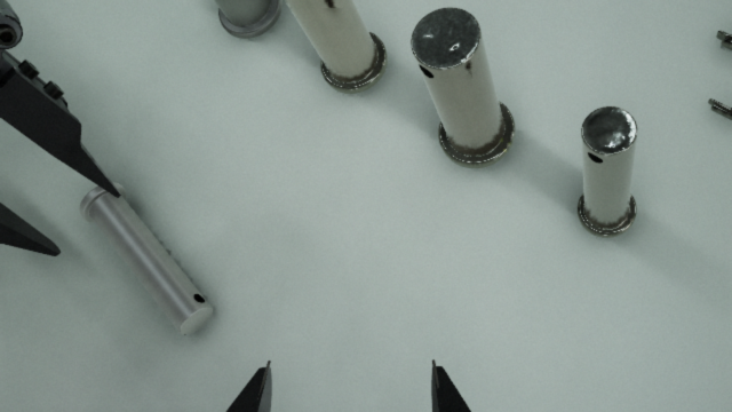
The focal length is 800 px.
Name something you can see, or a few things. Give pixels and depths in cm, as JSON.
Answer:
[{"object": "thin pin", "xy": [150, 256], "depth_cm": 28.1}, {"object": "silver metal pin", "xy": [466, 64], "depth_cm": 21.8}]

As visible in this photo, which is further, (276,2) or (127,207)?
(276,2)

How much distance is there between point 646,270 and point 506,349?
5.0 centimetres

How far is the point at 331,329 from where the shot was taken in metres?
0.271

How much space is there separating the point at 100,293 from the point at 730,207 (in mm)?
220

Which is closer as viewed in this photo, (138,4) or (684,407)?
(684,407)

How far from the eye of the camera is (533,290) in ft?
0.843

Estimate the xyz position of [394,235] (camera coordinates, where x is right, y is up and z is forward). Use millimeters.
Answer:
(10, -10, 276)

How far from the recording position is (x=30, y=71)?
9.12 inches

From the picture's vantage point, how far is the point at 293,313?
0.276 m

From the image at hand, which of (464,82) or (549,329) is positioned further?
(549,329)

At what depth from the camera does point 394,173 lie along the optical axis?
28.4cm

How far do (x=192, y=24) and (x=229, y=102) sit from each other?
4.2cm

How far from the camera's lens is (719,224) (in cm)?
24.9

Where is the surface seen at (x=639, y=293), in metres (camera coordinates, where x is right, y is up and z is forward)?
(0.085, -0.027, 0.248)

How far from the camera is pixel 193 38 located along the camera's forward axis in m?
0.327

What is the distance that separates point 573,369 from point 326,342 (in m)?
0.080

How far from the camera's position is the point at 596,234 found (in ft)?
0.835
